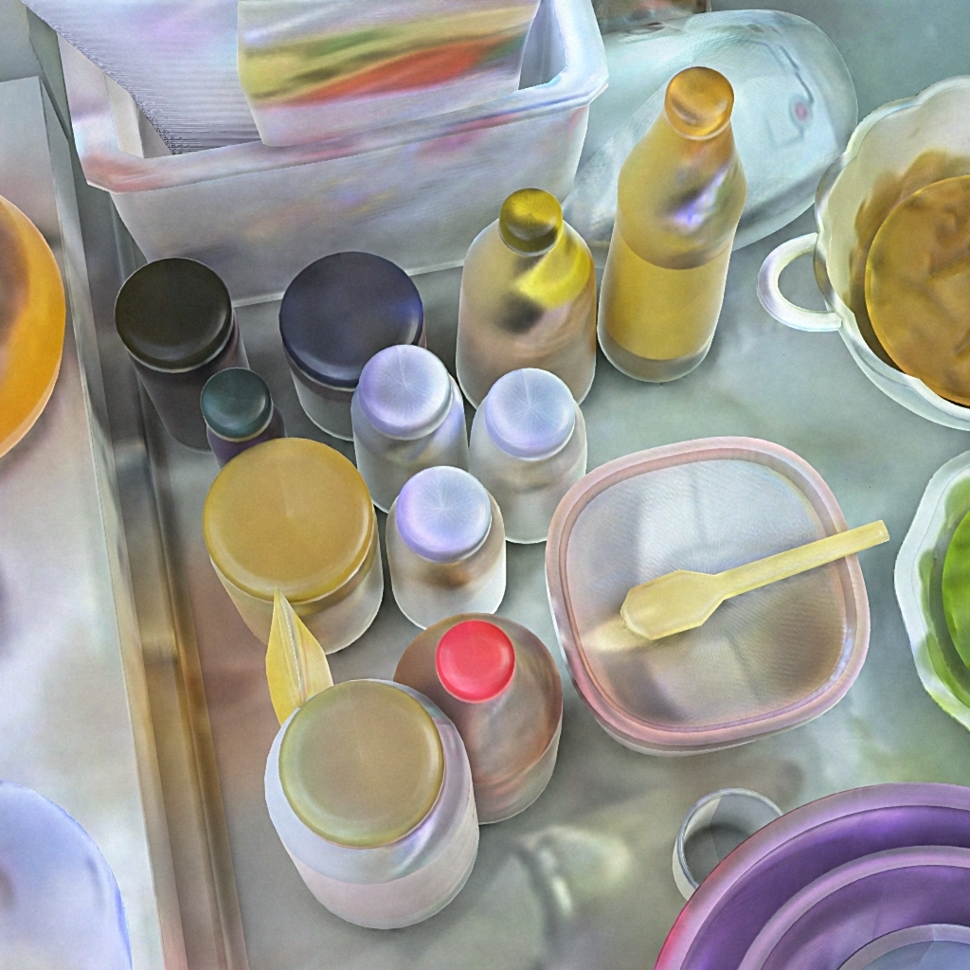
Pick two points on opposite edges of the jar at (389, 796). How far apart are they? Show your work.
True span: about 8.2 cm
Edge pixels: (286, 848), (467, 758)
Span in pixels = sqrt((467 - 286)^2 + (848 - 758)^2) = 202 px
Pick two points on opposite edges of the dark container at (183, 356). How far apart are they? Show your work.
True span: about 5.2 cm
Edge pixels: (139, 376), (240, 332)
Span in pixels = sqrt((240 - 139)^2 + (376 - 332)^2) = 110 px
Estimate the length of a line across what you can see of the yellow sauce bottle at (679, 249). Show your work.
True span: about 5.6 cm
Edge pixels: (612, 237), (729, 258)
Span in pixels = sqrt((729 - 612)^2 + (258 - 237)^2) = 119 px
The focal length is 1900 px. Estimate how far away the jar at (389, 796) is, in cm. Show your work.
Depth = focal length * true span / span in pixels = 1900 * 8.2 / 202 = 77.1 cm
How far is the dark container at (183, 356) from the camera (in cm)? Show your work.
Depth = focal length * true span / span in pixels = 1900 * 5.2 / 110 = 89.8 cm
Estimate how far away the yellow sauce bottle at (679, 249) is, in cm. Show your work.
Depth = focal length * true span / span in pixels = 1900 * 5.6 / 119 = 89.4 cm
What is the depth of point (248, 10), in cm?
73.8
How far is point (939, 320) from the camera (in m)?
0.97
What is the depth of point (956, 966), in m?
0.80
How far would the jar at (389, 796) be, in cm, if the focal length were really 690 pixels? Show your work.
Depth = focal length * true span / span in pixels = 690 * 8.2 / 202 = 28.0 cm
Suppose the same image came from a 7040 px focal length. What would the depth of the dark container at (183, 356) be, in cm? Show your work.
Depth = focal length * true span / span in pixels = 7040 * 5.2 / 110 = 332.8 cm
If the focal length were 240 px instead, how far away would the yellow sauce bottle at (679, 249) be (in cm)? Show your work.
Depth = focal length * true span / span in pixels = 240 * 5.6 / 119 = 11.3 cm
